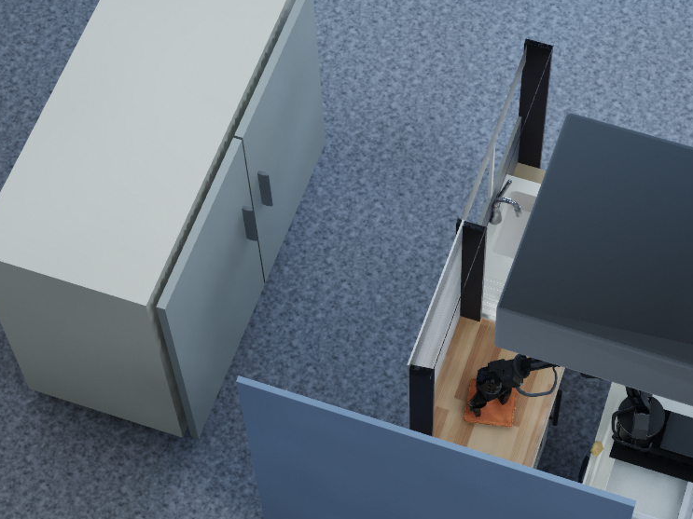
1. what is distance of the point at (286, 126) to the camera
443 centimetres
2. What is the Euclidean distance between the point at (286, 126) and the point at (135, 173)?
51 centimetres
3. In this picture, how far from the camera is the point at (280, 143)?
441 centimetres
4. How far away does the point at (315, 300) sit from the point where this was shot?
469 centimetres
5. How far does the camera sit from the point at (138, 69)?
417 centimetres
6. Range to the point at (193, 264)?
400 centimetres
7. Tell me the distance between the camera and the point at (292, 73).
433 centimetres
